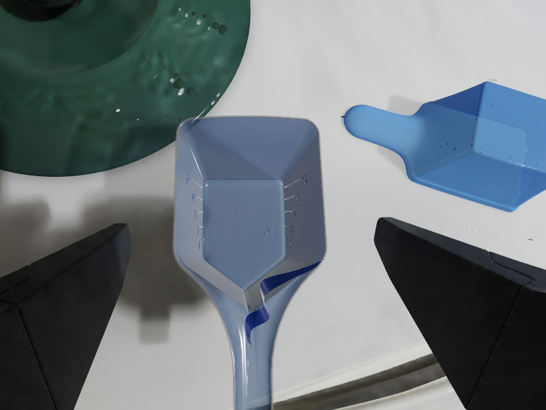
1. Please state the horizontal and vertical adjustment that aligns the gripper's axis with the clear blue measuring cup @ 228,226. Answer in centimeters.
1.0 centimeters left, 4.0 centimeters down
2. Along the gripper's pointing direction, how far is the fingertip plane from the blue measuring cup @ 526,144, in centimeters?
Around 6.5 centimeters
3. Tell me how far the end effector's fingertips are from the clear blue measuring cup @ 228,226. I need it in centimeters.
Around 9.0 centimeters
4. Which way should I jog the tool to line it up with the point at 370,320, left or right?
Right
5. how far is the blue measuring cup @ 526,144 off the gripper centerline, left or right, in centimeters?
15.3 centimeters right
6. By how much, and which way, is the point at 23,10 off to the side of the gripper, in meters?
0.145 meters left
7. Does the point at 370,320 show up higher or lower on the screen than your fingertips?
Lower
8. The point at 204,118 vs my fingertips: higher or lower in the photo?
Higher
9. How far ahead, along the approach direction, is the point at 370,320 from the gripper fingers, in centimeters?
Around 4.8 centimeters
